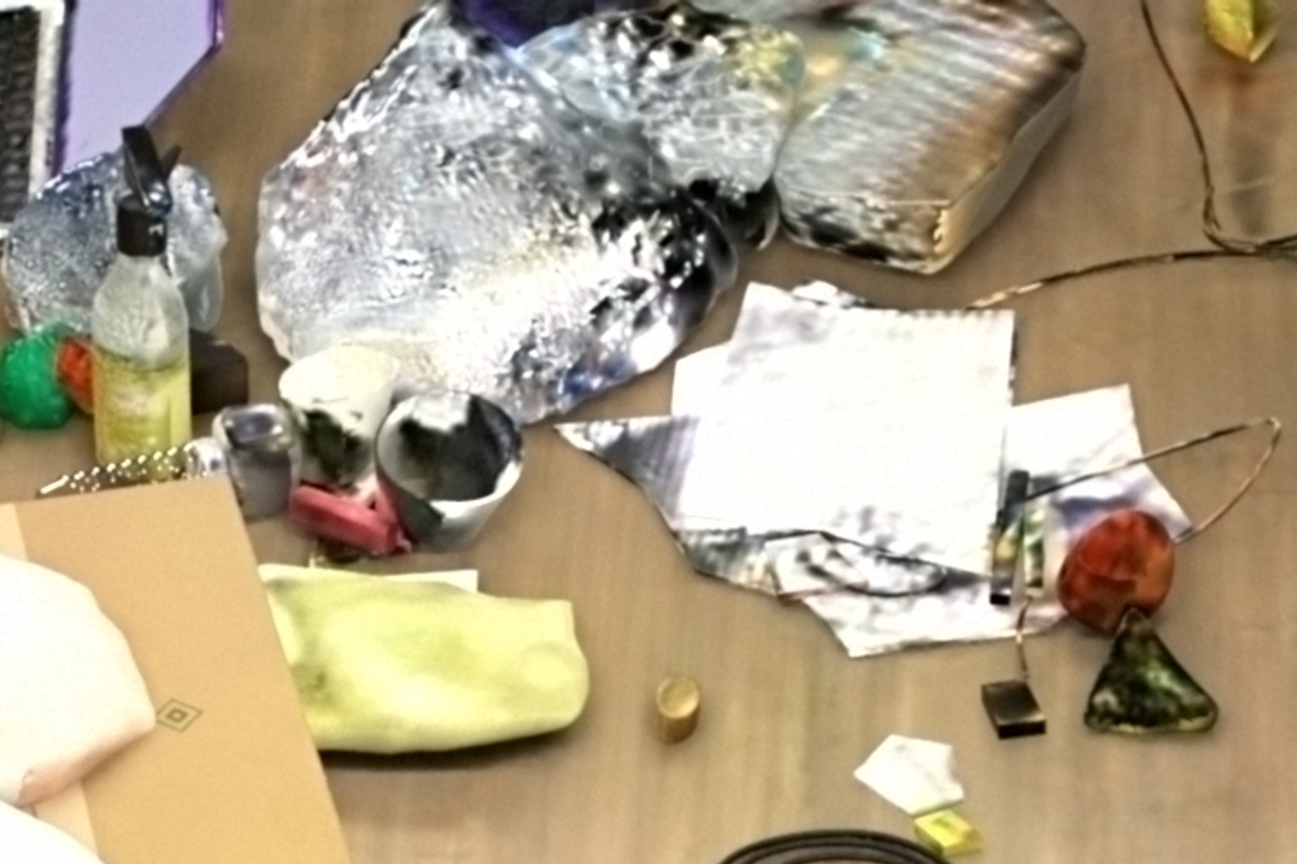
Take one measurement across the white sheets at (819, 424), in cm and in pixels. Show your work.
Physical size ≈ 20.7 cm
Opposite edges: (708, 412), (1000, 444)
Size in pixels = √((1000 - 708)² + (444 - 412)²) = 294 px
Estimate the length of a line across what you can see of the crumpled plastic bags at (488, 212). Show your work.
Physical size ≈ 37.6 cm
Opposite edges: (259, 212), (777, 212)
Size in pixels = 777 - 259 = 518 px
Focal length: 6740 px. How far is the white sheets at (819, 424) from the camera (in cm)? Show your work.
Depth = focal length · physical size / size in pixels = 6740 · 20.7 / 294 = 474.6 cm
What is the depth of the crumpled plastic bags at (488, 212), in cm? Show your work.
Depth = focal length · physical size / size in pixels = 6740 · 37.6 / 518 = 489.2 cm
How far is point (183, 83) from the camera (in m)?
4.81
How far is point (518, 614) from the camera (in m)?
4.53
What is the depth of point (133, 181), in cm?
457.3
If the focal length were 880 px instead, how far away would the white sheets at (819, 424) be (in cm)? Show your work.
Depth = focal length · physical size / size in pixels = 880 · 20.7 / 294 = 62.0 cm
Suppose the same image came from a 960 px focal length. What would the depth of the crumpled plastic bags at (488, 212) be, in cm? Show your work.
Depth = focal length · physical size / size in pixels = 960 · 37.6 / 518 = 69.7 cm
